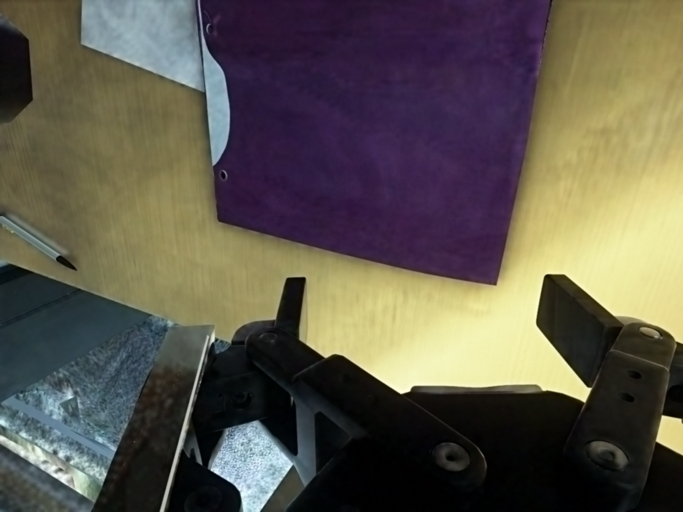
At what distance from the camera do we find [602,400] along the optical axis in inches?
3.31

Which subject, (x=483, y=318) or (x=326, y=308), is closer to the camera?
(x=483, y=318)

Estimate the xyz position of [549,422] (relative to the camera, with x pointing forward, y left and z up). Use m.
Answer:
(0.088, -0.042, -0.034)

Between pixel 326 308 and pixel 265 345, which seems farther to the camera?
pixel 326 308

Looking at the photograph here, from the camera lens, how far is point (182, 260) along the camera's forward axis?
422 millimetres

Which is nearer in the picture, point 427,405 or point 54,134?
point 427,405

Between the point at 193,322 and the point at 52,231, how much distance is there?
213mm

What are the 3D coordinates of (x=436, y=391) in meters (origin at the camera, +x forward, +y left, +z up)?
(0.098, -0.021, -0.031)

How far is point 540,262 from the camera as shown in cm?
27.6

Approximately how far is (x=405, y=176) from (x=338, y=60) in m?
0.08

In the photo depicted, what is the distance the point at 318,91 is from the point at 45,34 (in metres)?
0.29

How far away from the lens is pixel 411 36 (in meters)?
0.24

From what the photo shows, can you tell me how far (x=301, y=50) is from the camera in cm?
27.8

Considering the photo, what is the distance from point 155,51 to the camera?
13.67 inches

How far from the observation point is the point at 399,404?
8.4 centimetres

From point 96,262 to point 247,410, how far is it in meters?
0.45

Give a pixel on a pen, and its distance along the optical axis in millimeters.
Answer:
(14, 228), 522 millimeters

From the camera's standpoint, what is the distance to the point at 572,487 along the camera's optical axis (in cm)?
7.2
